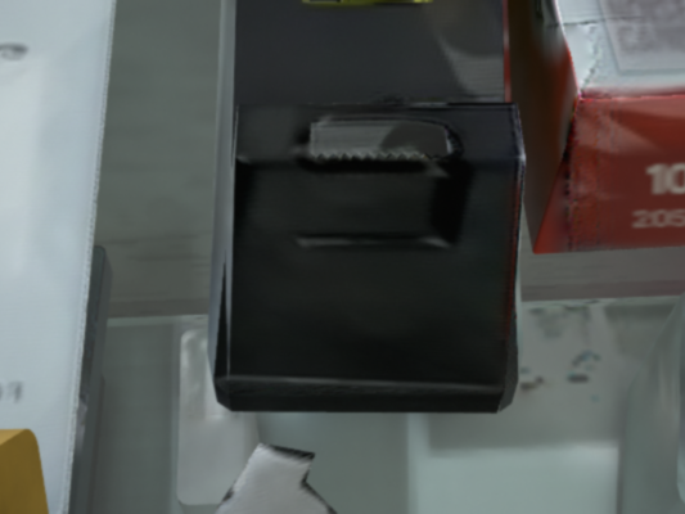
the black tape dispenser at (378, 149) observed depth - 5.1in
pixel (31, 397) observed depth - 7.4in
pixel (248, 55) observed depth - 6.6in
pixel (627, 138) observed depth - 6.7in
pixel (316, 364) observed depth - 6.7in
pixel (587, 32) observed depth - 6.7in
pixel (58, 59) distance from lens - 9.5in
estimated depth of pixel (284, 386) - 6.9in
